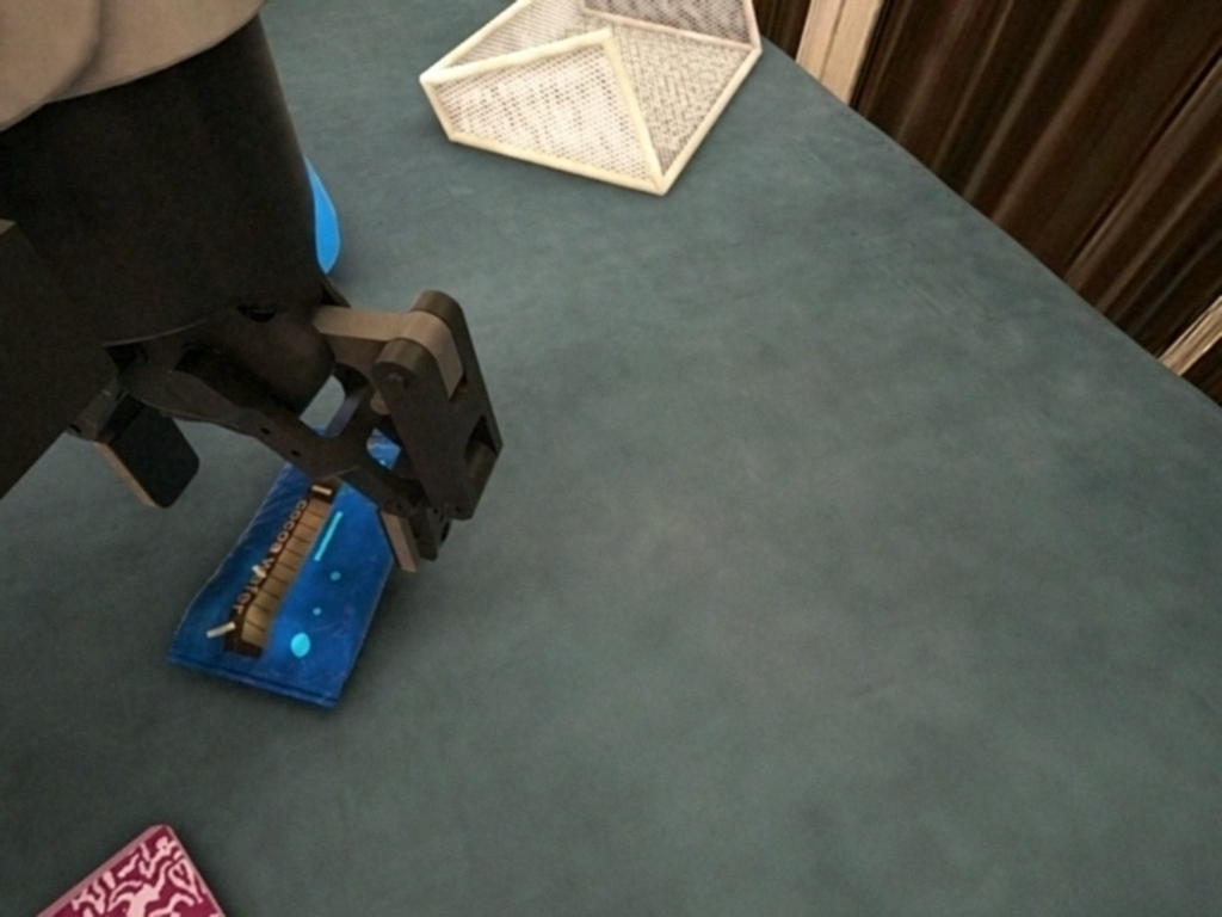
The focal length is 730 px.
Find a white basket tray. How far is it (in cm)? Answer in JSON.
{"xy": [513, 90], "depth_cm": 41.8}
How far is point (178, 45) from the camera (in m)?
0.11
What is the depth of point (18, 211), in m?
0.11
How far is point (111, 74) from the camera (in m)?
0.10
